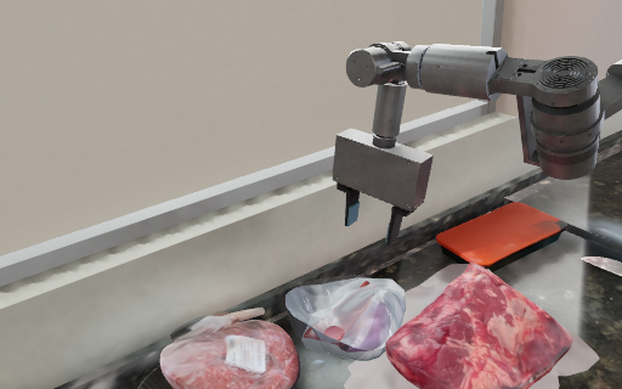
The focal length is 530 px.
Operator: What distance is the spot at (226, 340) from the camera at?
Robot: 815 millimeters
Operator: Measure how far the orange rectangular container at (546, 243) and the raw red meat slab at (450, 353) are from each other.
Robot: 473 millimeters
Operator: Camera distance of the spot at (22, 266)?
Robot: 792 millimeters
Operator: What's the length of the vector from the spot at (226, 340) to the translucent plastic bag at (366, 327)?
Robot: 232 millimeters
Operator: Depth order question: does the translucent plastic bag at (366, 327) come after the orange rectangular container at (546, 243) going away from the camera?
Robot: nope
